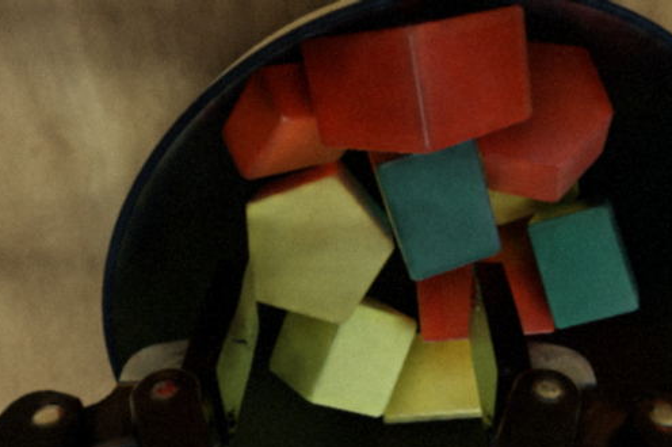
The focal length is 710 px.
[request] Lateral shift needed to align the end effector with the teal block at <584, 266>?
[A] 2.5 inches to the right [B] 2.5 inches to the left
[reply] [A]
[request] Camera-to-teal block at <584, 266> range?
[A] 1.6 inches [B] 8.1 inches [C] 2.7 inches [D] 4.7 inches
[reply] [B]
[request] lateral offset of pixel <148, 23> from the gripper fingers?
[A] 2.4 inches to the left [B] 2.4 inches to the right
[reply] [A]
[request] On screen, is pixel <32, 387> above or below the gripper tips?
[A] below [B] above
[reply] [A]
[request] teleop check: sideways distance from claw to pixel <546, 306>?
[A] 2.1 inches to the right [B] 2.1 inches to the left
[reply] [A]
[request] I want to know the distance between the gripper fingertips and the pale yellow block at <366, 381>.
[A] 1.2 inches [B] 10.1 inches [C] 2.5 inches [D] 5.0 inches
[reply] [C]
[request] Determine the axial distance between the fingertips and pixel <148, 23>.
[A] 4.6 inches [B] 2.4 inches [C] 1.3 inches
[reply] [B]
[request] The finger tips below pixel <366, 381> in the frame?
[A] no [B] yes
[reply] [A]
